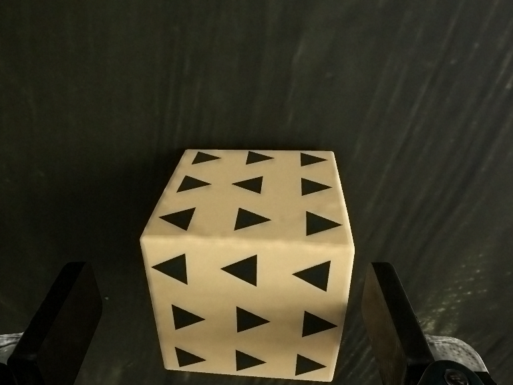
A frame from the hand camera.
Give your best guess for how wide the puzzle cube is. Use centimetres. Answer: 5.6 cm
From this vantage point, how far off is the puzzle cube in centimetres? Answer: 10.2 cm
